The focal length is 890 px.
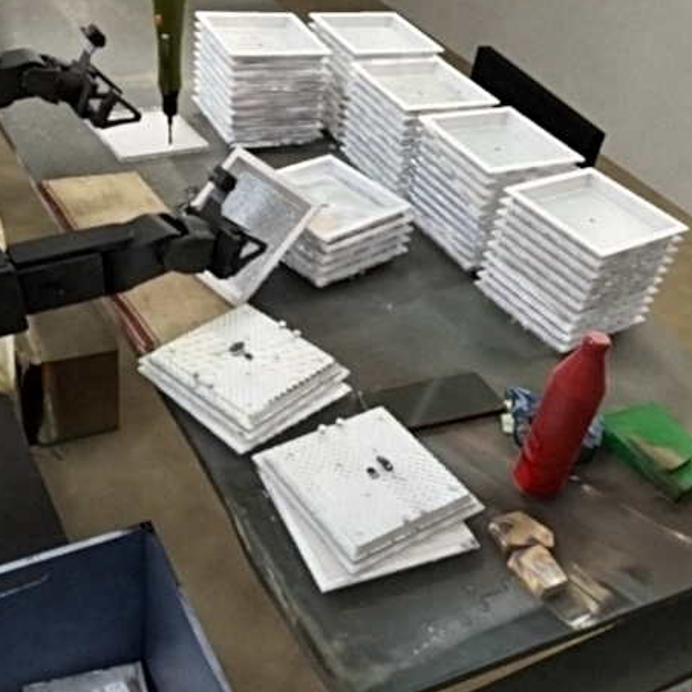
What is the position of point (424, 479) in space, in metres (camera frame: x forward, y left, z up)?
(1.041, -0.094, -0.159)

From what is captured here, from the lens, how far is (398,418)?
118.7 cm

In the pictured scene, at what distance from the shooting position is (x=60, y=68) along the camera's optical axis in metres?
1.468

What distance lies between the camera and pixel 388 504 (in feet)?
3.277

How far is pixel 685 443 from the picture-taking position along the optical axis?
48.18 inches

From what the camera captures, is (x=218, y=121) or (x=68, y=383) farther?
(x=68, y=383)

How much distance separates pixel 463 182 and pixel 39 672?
3.632 ft

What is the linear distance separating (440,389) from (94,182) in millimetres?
731

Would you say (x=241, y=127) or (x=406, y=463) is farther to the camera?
(x=241, y=127)

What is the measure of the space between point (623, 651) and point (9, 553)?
102.8 centimetres

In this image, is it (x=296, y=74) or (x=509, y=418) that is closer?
(x=509, y=418)

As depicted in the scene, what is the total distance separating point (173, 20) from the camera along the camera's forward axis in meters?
1.150

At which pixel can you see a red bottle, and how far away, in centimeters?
(554, 418), 104.9 centimeters

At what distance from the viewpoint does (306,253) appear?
1.411m

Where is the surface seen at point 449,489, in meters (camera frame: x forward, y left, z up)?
(1.034, -0.122, -0.169)

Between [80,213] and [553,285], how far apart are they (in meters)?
0.768

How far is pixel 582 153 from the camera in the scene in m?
1.528

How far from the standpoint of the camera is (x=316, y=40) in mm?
1732
